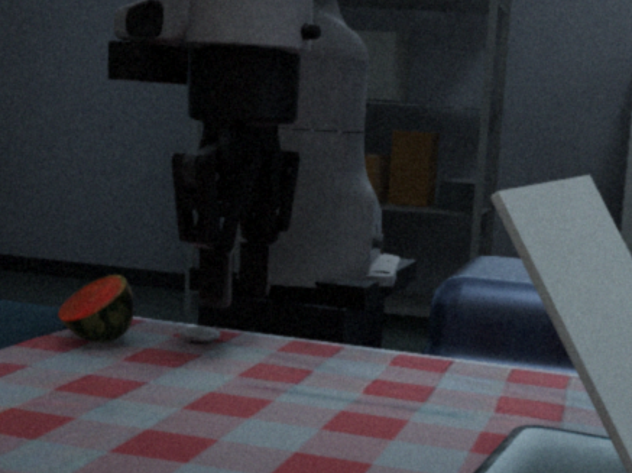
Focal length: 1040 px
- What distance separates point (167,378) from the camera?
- About 652 mm
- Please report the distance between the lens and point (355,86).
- About 941 mm
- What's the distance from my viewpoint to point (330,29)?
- About 934 mm
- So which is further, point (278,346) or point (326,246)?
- Point (326,246)
